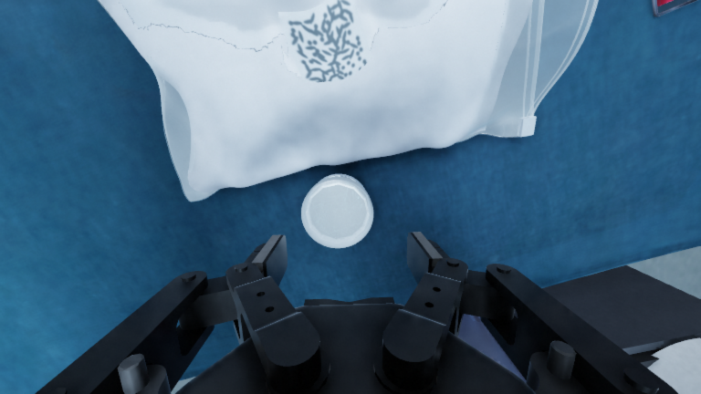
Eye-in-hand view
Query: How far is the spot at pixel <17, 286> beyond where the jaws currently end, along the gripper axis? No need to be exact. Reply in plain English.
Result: The fingertips would draw level with the spot at pixel <17, 286> after a forward move of 8 cm.
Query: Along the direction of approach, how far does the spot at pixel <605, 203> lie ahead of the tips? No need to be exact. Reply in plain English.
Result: For the fingertips to be even with the spot at pixel <605, 203>, the arm must advance 7 cm.
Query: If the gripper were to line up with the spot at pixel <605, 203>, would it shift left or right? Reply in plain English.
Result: Relative to the gripper, the spot at pixel <605, 203> is on the right.
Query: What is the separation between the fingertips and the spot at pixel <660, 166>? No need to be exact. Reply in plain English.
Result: Right now, the spot at pixel <660, 166> is 29 cm from the gripper tips.
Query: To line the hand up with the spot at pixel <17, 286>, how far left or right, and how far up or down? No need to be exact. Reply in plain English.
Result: Lining the jaws up with the spot at pixel <17, 286> requires a translation of 32 cm left and 7 cm down.
